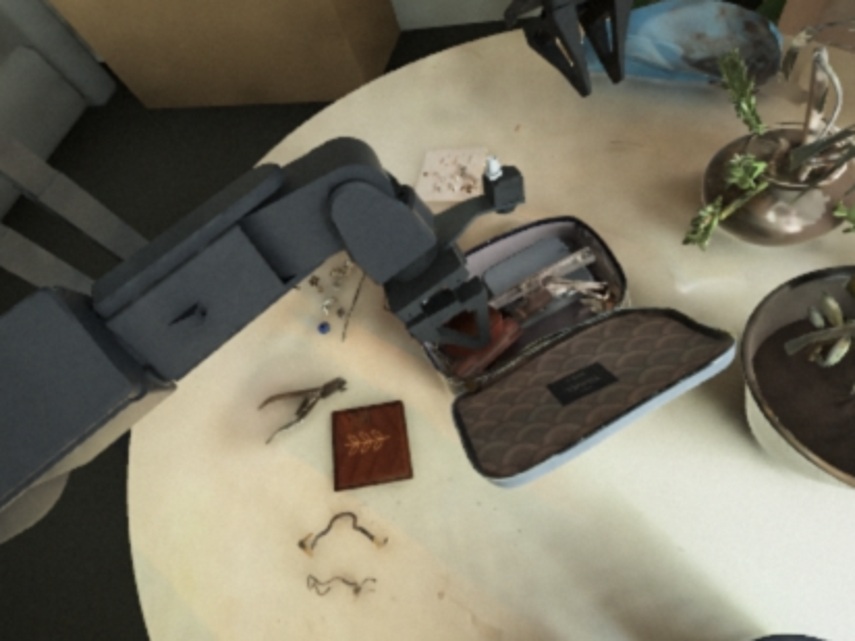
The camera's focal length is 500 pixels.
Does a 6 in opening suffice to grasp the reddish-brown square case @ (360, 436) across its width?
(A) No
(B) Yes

B

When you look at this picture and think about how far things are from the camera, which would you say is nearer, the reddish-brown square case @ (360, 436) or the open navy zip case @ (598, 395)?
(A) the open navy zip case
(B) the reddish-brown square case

A

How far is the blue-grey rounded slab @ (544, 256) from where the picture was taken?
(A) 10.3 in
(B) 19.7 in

B

